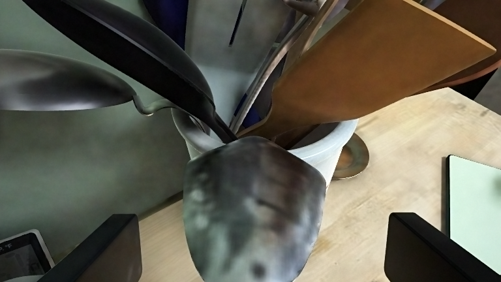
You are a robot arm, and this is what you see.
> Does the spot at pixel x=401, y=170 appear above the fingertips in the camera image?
yes
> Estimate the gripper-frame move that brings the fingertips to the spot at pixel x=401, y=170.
8.0 in right, 2.4 in down, 10.9 in forward
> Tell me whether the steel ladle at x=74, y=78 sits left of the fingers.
yes
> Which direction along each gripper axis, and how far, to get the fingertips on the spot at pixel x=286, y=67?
0.9 in right, 2.5 in up, 5.3 in forward
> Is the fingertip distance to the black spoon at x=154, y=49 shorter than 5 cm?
no
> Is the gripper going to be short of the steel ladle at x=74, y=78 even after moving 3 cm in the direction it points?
yes
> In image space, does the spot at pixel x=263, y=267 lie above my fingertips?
no
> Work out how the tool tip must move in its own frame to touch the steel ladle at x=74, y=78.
3.6 in left, 2.1 in up, 2.0 in forward
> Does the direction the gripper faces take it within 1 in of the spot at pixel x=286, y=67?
no
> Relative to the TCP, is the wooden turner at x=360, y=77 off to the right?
yes
